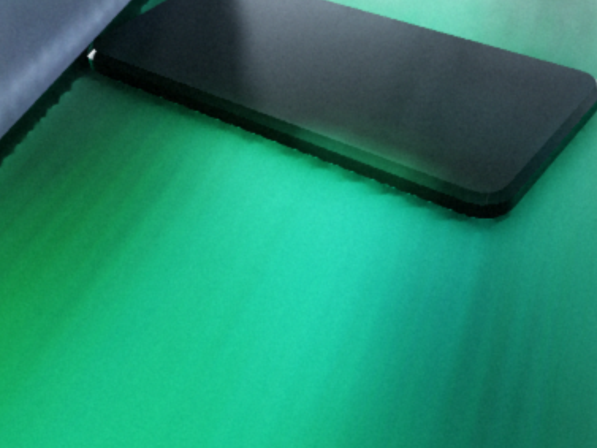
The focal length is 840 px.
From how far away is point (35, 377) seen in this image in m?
0.210

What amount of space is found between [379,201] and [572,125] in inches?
2.60

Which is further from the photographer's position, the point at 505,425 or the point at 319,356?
the point at 319,356

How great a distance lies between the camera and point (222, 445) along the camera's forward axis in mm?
189

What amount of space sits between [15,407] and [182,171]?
0.096 meters

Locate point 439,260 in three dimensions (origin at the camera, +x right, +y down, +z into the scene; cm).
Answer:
(3.9, 1.0, 22.9)

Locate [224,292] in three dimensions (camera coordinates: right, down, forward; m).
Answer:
(-0.020, 0.018, 0.227)

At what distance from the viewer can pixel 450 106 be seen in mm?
269

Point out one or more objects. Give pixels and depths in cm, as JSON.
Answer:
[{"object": "black phone", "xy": [445, 146], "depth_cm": 25.3}]

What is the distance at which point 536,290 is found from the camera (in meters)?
0.217

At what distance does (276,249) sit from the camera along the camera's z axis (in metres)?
0.238

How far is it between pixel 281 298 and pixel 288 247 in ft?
0.066

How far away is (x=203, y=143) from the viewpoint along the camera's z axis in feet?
0.924

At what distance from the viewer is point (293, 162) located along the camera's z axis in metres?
0.269

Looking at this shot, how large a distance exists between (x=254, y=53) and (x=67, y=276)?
4.46 inches

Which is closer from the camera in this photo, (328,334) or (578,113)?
(328,334)

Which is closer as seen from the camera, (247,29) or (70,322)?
(70,322)

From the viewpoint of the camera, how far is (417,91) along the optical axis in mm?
277
